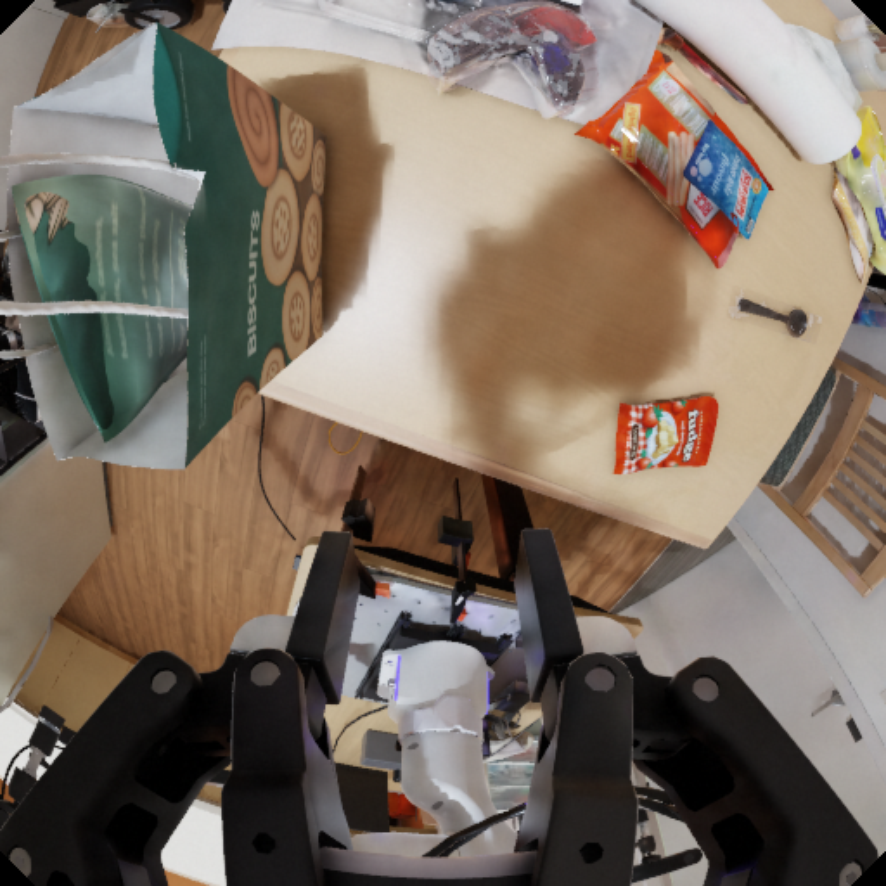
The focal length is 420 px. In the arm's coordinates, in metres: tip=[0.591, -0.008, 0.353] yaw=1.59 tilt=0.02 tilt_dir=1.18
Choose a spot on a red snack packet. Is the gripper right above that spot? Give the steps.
Red snack packet: at (658, 424)
Spot straight below the gripper: (433, 307)
Gap right in the image ≈ 0.266 m
Gap up in the image ≈ -0.124 m
Image right, in the arm's axes = (cos(yaw), sin(yaw)) = (cos(1.59), sin(1.59)) = (-0.019, 1.000)
Image up, in the arm's axes = (-sin(yaw), cos(yaw)) = (-1.000, -0.019)
Move = gap right × image right + gap up × image up = 0.266 × (-0.019, 1.000) + (-0.124) × (-1.000, -0.019) = (0.119, 0.268) m
New position = tip + move = (0.591, -0.008) + (0.119, 0.268) = (0.710, 0.260) m
Distance to move = √(0.119² + 0.268²) = 0.293 m
Lined up (within 0.02 m)? 0.293 ≥ 0.02, so no
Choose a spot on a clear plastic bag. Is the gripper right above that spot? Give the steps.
Clear plastic bag: at (495, 35)
Spot straight below the gripper: (433, 307)
Gap right in the image ≈ 0.053 m
Gap up in the image ≈ 0.264 m
Image right, in the arm's axes = (cos(yaw), sin(yaw)) = (cos(1.59), sin(1.59)) = (-0.019, 1.000)
Image up, in the arm's axes = (-sin(yaw), cos(yaw)) = (-1.000, -0.019)
Move = gap right × image right + gap up × image up = 0.053 × (-0.019, 1.000) + 0.264 × (-1.000, -0.019) = (-0.265, 0.048) m
New position = tip + move = (0.591, -0.008) + (-0.265, 0.048) = (0.326, 0.040) m
Distance to move = √((-0.265)² + 0.048²) = 0.269 m
Lined up (within 0.02 m)? 0.269 ≥ 0.02, so no
